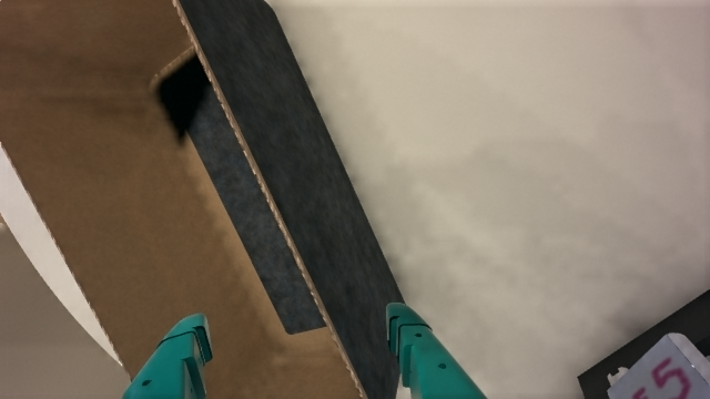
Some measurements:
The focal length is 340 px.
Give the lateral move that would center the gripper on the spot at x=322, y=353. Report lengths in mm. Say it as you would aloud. nineteen millimetres left
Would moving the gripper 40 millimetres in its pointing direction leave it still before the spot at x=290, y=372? yes
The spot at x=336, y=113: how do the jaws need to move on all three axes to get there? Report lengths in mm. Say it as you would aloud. seven millimetres left, thirty-five millimetres up and one hundred thirty-three millimetres forward
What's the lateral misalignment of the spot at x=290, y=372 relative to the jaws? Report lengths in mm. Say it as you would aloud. forty-two millimetres left
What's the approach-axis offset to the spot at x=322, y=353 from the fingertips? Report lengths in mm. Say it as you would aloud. one hundred two millimetres
